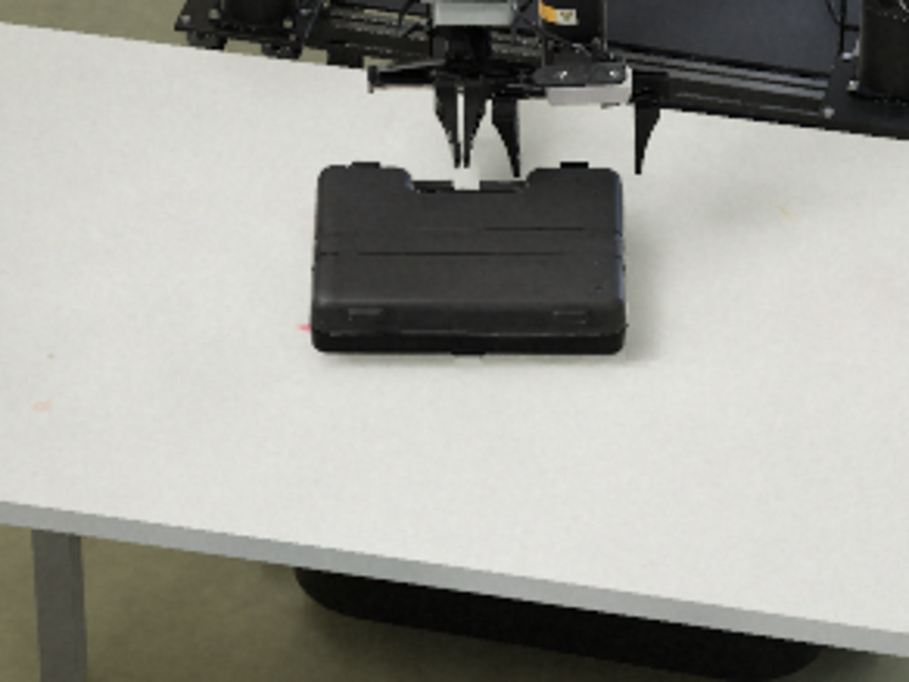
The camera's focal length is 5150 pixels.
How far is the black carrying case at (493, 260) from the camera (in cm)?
442.8
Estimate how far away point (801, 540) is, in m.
4.21
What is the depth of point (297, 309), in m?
4.46
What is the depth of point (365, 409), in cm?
434.6
